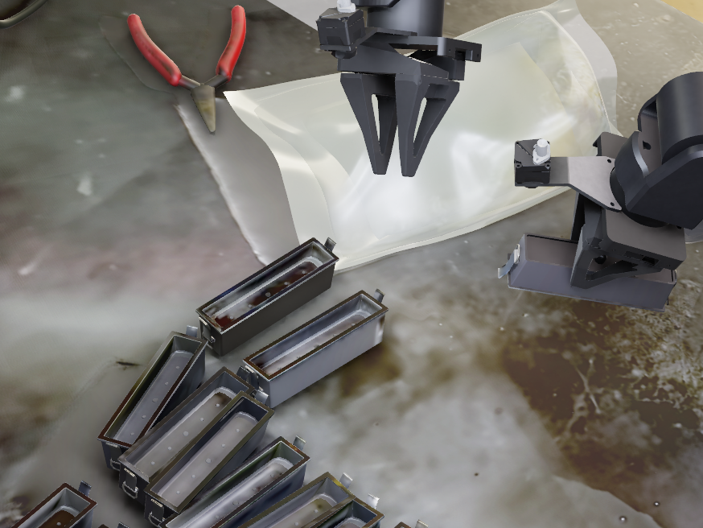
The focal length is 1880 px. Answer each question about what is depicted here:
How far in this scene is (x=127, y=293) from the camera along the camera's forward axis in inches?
61.39

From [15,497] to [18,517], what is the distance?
18 mm

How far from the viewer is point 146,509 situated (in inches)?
54.28

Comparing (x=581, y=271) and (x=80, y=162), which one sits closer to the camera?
(x=581, y=271)

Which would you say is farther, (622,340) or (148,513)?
(622,340)

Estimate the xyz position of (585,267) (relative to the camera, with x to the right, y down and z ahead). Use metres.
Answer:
(0.175, 0.003, 1.406)

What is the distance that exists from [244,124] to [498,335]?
0.33 metres

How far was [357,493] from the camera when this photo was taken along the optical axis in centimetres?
143.1

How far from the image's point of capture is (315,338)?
4.927 feet

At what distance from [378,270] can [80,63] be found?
1.217ft

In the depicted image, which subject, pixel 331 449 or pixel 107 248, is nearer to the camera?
pixel 331 449

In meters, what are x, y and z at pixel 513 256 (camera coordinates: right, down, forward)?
(0.124, -0.006, 1.438)

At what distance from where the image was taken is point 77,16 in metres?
1.80

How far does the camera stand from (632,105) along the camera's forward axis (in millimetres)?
1745

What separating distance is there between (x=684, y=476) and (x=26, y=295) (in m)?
0.55

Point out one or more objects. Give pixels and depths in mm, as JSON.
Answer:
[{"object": "dark rectangular metal tray", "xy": [273, 303], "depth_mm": 1511}, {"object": "grey rectangular metal tray", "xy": [323, 342], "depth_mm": 1498}]

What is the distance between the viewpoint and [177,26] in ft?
5.88

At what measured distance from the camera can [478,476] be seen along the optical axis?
1.45 m
